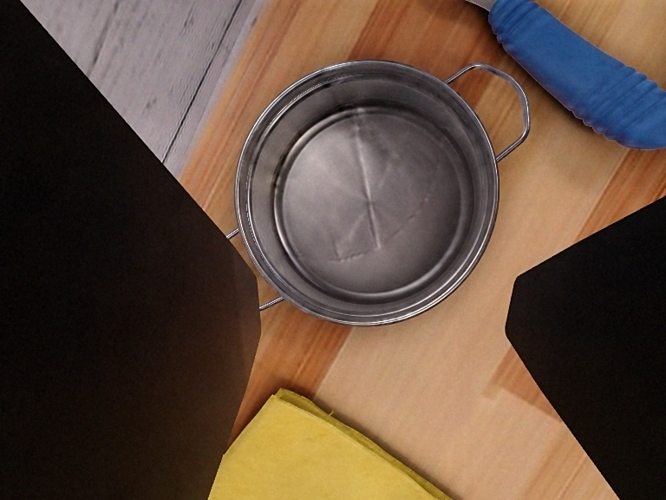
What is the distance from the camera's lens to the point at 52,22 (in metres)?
0.120

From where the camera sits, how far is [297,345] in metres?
0.188

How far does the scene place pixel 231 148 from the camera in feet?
0.647

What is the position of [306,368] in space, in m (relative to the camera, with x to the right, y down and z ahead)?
(-0.012, 0.054, 0.187)

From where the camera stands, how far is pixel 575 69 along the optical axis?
0.499ft

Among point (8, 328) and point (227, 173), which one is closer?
point (8, 328)

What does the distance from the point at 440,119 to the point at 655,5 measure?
92mm

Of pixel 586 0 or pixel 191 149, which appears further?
pixel 191 149

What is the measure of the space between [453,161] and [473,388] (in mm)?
95

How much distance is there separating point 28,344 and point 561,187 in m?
0.182

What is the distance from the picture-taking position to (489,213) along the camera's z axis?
5.61 inches

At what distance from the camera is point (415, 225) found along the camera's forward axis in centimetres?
17.6

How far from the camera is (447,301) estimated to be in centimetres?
17.4

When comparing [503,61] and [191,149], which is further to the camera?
[191,149]

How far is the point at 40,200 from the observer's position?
2.1 centimetres

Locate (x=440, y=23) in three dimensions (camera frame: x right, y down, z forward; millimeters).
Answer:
(46, -98, 177)

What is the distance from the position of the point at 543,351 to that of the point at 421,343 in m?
0.118
